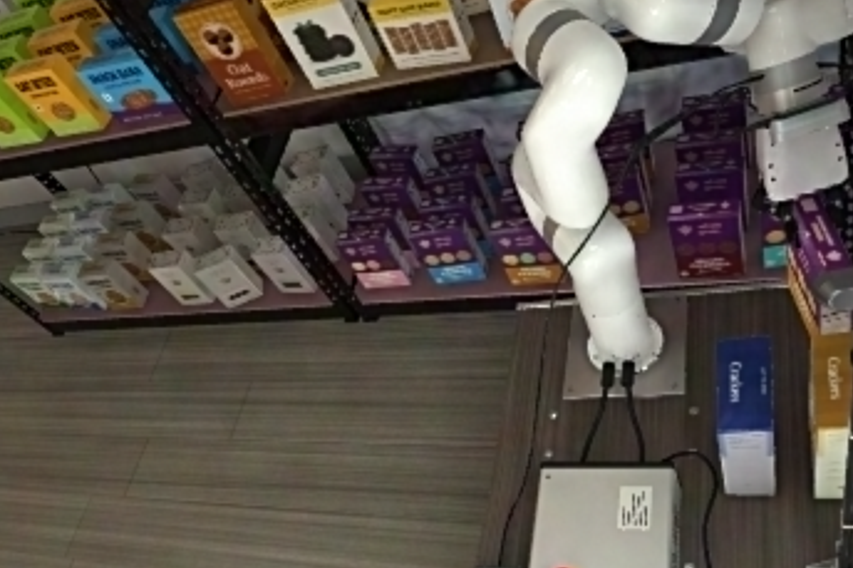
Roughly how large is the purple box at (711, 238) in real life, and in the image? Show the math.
Actual span ≈ 14.0 cm
Opposite edges: (672, 242), (743, 235)
Span in the image = √((743 − 672)² + (242 − 235)²) = 71 px
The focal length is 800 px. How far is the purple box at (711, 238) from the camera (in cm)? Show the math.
Distance = focal length × actual span / span in the image = 800 × 14.0 / 71 = 157.7 cm
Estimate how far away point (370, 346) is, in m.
2.18
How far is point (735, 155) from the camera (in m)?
1.73
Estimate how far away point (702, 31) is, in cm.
92.5
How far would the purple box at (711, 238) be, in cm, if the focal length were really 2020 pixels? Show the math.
Distance = focal length × actual span / span in the image = 2020 × 14.0 / 71 = 398.3 cm
